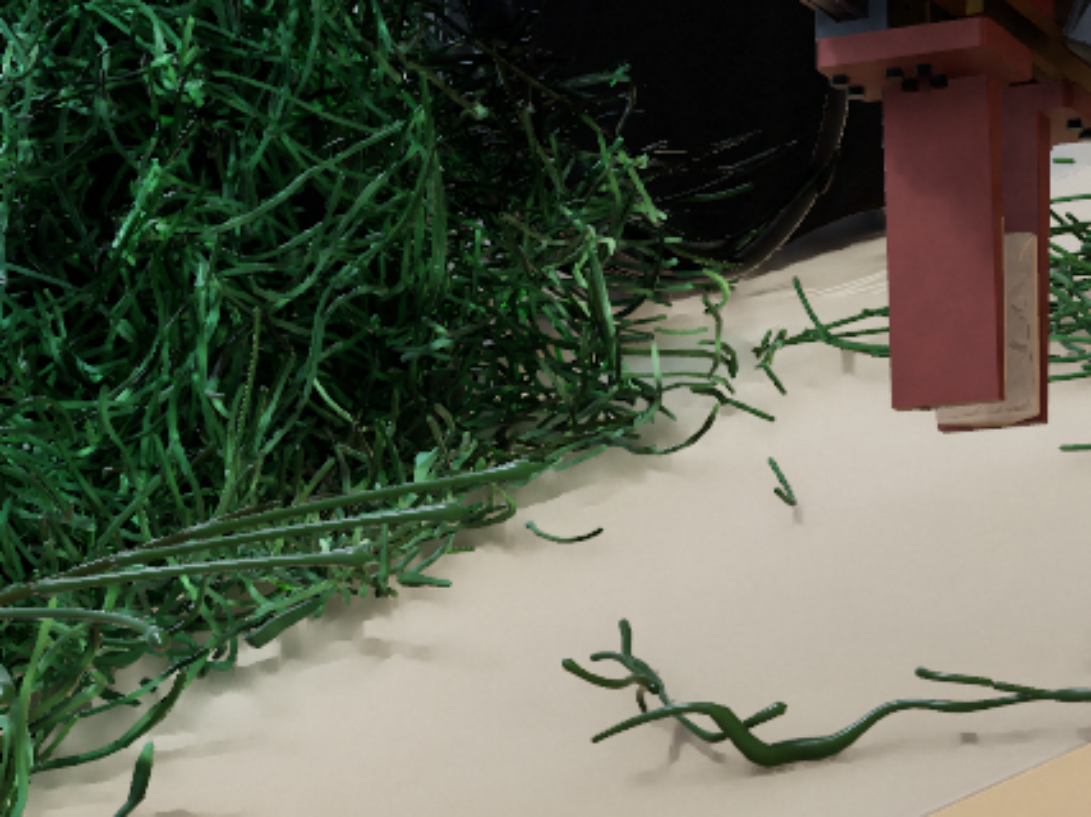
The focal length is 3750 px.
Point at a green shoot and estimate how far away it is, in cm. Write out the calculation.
Location: (126, 560)
Edge pixels: (115, 558), (469, 508)
Apparent span = √((469 − 115)² + (558 − 508)²) = 358 px
Real span ≈ 6.2 cm
Distance = focal length × real span ÷ apparent span = 3750 × 6.2 ÷ 358 = 64.9 cm
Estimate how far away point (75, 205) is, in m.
0.993
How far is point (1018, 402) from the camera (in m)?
0.771
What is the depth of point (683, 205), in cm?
124.4
